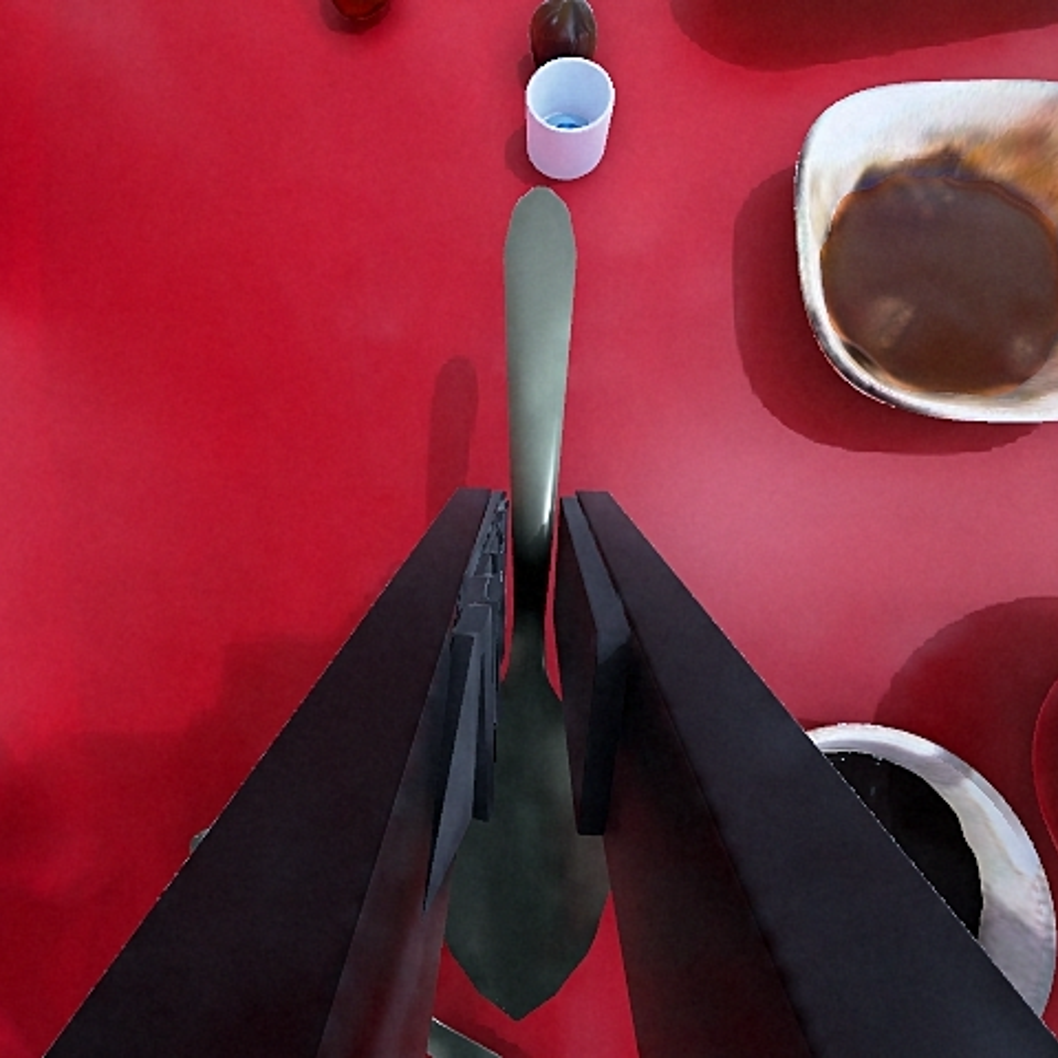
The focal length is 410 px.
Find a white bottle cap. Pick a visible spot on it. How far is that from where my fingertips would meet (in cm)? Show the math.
Where the fingertips would meet: pixel (531, 559), depth ~ 8.3 cm
White bottle cap: pixel (578, 89), depth ~ 14.8 cm
Forward = object depth - fingertip depth = 14.8 - 8.3 = 6.5 cm
Right of the fingertips ~ 1.9 cm
Down from the fingertips ~ -16.5 cm
Distance = sqrt(forward**2 + right**2 + down**2) = sqrt(6.5**2 + 1.9**2 + (-16.5)**2) = 17.8 cm
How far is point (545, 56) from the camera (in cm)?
14.9
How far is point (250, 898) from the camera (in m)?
0.017
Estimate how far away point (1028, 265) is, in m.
0.137
